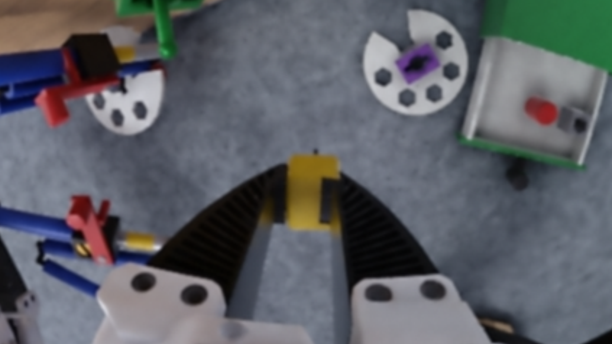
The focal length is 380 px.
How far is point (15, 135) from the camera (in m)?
0.285
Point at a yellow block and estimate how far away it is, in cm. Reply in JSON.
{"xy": [307, 177], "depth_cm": 10.9}
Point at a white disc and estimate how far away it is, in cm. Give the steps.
Position in the image: (378, 45)
Endpoints: (373, 91), (459, 37)
Span in the image = √((459 - 373)² + (91 - 37)²) = 102 px
True span ≈ 6.3 cm
Distance from the camera = focal length × true span / span in the image = 380 × 6.3 / 102 = 23.5 cm
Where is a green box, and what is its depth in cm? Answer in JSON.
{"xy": [579, 25], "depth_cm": 16.9}
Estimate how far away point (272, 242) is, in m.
0.269
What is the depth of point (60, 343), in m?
0.350
